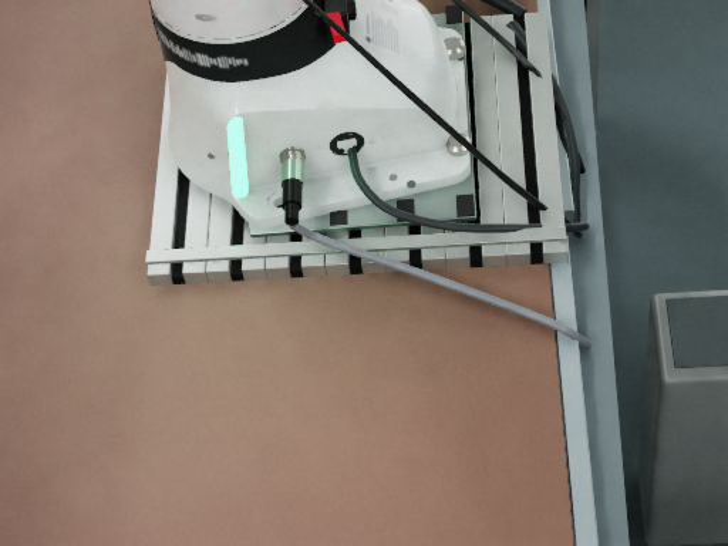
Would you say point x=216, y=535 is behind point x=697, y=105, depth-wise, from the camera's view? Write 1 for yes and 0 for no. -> 0
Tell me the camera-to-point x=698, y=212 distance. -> 206.4 cm
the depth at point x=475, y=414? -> 103.9 cm
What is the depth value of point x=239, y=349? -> 108.5 cm
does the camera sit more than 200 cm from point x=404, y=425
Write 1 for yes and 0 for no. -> 0
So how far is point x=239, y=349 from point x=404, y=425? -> 12.5 cm
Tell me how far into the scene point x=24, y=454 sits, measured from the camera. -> 105.3 cm
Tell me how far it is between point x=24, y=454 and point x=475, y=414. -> 28.6 cm
